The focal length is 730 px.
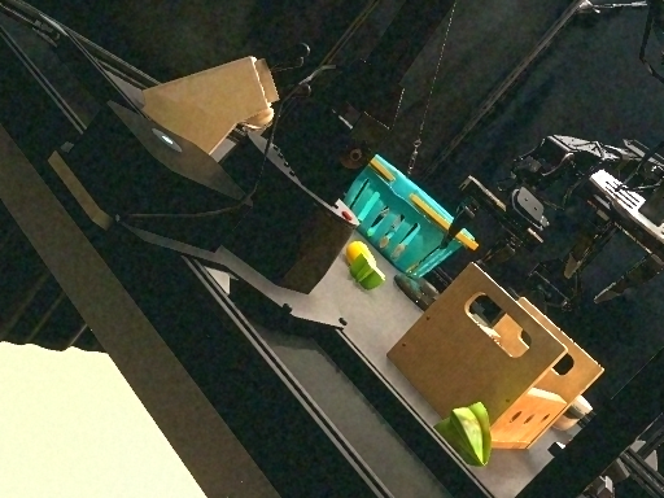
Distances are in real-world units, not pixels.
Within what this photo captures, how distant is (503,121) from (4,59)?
1.27 m

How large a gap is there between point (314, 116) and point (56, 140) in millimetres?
212

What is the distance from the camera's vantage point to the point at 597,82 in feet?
5.25

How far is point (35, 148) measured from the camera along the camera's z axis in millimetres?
569

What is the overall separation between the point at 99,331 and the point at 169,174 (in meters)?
0.17

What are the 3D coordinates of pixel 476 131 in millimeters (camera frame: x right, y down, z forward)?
(343, -278, 1718)

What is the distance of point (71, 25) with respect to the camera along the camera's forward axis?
2.922ft

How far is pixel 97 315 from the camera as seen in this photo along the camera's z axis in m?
0.56

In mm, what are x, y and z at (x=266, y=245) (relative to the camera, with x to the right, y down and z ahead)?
(-51, -3, 568)

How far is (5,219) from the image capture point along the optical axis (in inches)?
40.90

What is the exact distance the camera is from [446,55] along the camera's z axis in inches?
58.02

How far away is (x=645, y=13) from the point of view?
1584 millimetres

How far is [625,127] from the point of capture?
1568 millimetres

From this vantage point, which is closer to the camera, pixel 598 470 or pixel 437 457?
pixel 598 470

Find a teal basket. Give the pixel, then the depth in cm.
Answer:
(403,201), 128.0 cm

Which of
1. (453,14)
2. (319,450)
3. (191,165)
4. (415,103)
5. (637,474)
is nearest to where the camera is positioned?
(319,450)

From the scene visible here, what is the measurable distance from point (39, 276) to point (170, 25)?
46.0 cm

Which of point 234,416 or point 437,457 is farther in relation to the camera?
point 437,457

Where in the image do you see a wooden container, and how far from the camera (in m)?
(454, 350), 0.699 m

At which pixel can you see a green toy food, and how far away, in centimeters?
(371, 274), 93.4 centimeters
